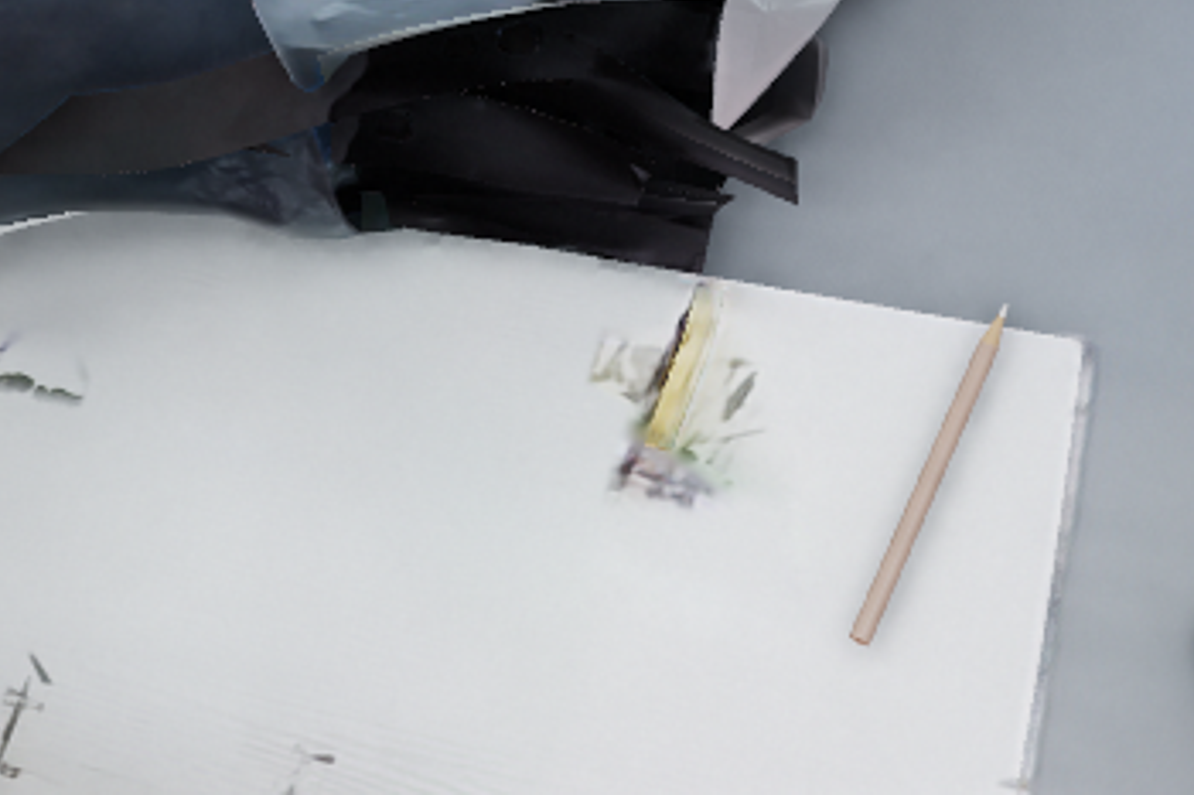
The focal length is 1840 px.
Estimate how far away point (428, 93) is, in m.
0.67
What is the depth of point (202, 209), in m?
0.74
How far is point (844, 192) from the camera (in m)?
0.72
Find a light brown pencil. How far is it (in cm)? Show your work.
Pixel: (963, 397)
Opposite edges: (857, 644), (1006, 306)
Apparent span = sqrt((1006 - 857)^2 + (644 - 306)^2) = 369 px
Actual span ≈ 13.6 cm
Depth = focal length * actual span / apparent span = 1840 * 13.6 / 369 = 67.8 cm
